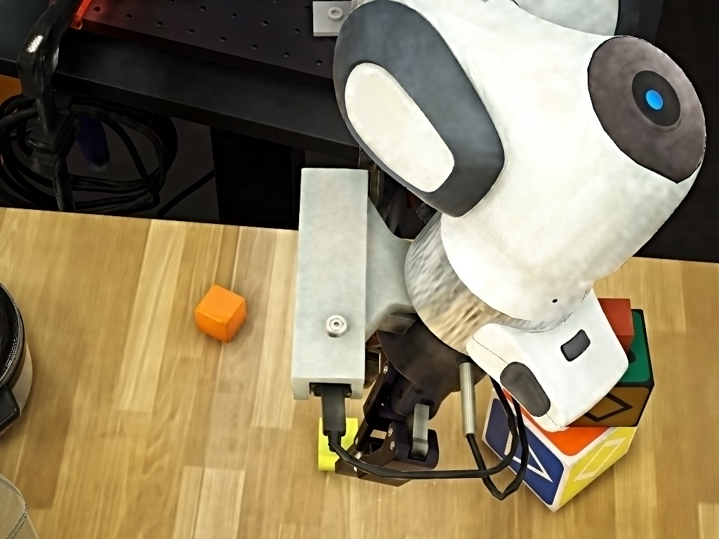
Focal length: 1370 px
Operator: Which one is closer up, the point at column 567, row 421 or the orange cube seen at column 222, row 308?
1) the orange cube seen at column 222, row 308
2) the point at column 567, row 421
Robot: 2)
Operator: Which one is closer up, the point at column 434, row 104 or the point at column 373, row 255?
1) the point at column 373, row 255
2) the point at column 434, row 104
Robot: 2)
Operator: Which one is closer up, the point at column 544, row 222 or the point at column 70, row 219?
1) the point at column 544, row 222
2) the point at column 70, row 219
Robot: 1)
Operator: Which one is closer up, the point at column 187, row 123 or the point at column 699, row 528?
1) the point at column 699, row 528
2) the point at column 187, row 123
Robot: 1)
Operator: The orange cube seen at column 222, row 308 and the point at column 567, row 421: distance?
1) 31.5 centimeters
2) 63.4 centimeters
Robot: 1)
